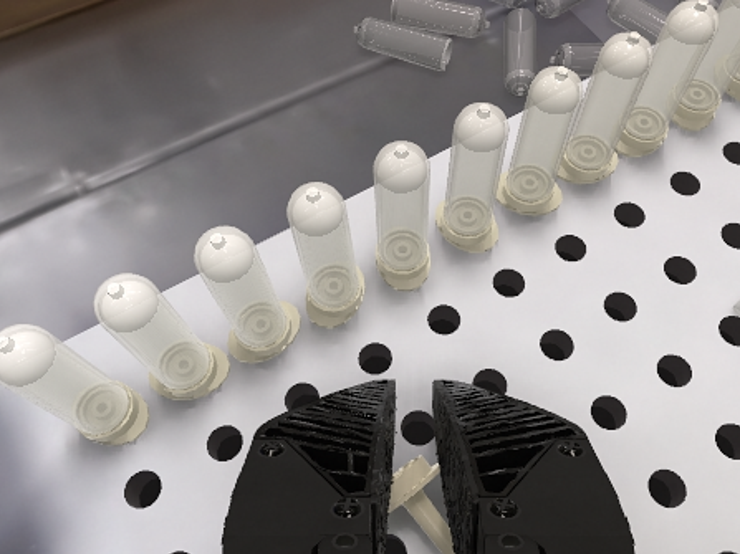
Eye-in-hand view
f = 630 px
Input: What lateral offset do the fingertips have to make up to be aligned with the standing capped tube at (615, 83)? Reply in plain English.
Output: To line the gripper up with the standing capped tube at (615, 83), it needs to move 5.6 cm to the right.
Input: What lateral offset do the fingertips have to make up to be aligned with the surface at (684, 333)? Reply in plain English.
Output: To line the gripper up with the surface at (684, 333), it needs to move 8.2 cm to the right.
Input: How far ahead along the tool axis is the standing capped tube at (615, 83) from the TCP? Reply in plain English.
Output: In the gripper's forward direction, the gap from the tips to the standing capped tube at (615, 83) measures 2.5 cm.
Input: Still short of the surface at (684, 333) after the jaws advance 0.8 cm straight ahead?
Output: Yes.
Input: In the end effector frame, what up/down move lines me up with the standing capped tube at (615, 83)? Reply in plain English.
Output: Looking through the wrist camera, the vertical separation between the gripper's forward line and the standing capped tube at (615, 83) is 8.4 cm up.
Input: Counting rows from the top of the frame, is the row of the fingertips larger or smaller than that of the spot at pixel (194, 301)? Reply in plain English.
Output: The row number is larger for the fingertips.
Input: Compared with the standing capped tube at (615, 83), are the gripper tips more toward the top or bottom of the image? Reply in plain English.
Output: The gripper tips are nearer the bottom of the image than the standing capped tube at (615, 83).
